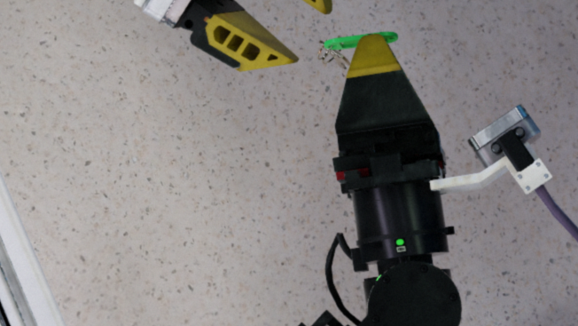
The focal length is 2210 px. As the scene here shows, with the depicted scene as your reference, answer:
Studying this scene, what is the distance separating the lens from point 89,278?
167.9 centimetres

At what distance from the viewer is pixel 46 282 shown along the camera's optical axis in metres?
1.699

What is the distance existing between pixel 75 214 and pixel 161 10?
1.097ft

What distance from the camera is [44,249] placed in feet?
5.521

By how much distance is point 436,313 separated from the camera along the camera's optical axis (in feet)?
4.321

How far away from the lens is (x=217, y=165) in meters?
1.689

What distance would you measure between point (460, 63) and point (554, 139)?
0.092m

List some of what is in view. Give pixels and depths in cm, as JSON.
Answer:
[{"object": "green key tag", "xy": [337, 44], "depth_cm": 143.4}]

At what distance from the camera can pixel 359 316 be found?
167.2 cm

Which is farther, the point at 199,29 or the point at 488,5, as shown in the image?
the point at 488,5

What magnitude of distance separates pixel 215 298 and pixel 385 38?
0.323 metres

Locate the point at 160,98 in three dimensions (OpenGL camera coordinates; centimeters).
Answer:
(-9.8, 5.0, -169.7)

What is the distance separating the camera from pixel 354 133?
1.400m

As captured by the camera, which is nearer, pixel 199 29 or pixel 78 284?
pixel 199 29

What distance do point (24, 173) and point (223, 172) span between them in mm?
153

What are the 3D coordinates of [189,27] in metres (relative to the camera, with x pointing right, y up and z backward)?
(-0.066, 0.089, -1.460)

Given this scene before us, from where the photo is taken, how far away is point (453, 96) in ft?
5.553
